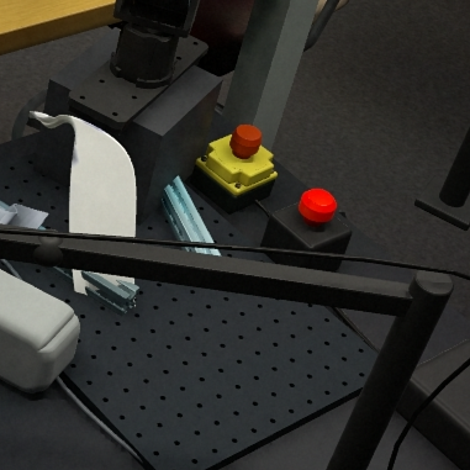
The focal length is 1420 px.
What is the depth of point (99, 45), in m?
1.57
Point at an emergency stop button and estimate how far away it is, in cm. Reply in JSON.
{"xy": [218, 175], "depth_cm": 160.6}
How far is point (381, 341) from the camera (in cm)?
150.1
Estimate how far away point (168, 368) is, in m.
1.39
